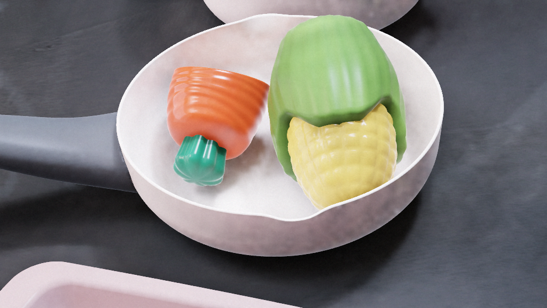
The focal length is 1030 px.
Depth-wise, of the point at (174,145) and the point at (251,239), the nearer is the point at (251,239).
The point at (147,230) has a depth from the camera of 36.2 centimetres.
The distance between the camera and the point at (184,253) comes out to 35.2 centimetres.
Measured from the camera, the point at (299,213) is 35.9 centimetres away.
